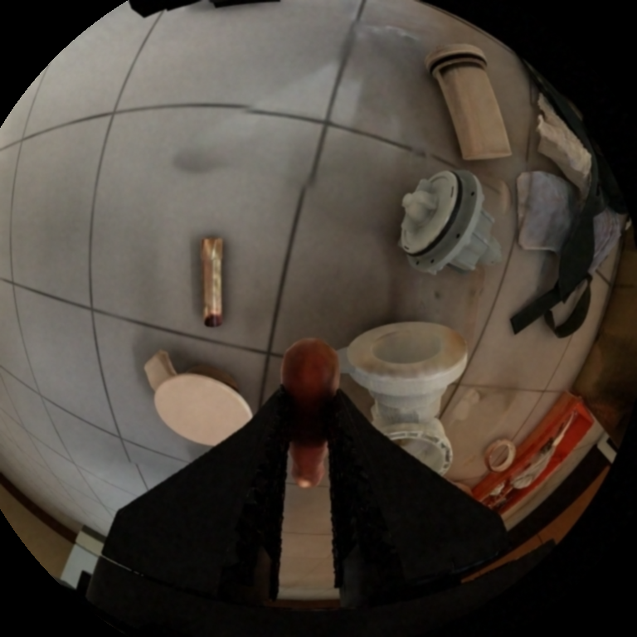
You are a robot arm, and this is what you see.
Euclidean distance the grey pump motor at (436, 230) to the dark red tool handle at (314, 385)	99 mm
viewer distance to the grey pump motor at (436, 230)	117 mm
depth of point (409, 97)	147 mm
